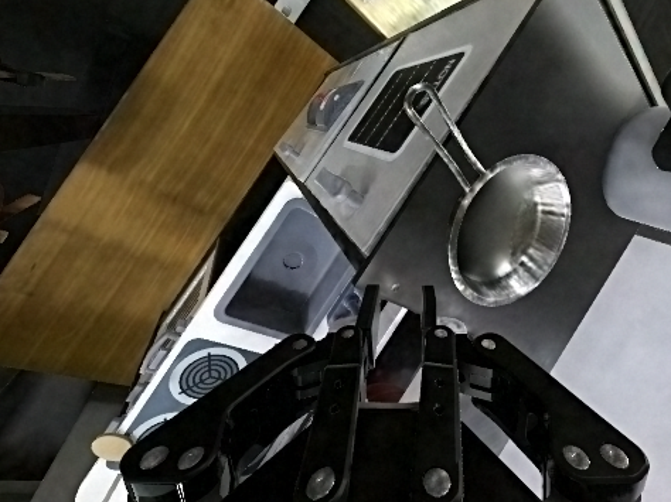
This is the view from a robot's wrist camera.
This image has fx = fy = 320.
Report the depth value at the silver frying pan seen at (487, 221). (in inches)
9.5
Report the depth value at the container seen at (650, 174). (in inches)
8.2
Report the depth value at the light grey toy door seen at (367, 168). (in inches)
12.2
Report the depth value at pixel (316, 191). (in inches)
16.3
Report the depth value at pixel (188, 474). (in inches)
3.7
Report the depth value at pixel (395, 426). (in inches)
3.8
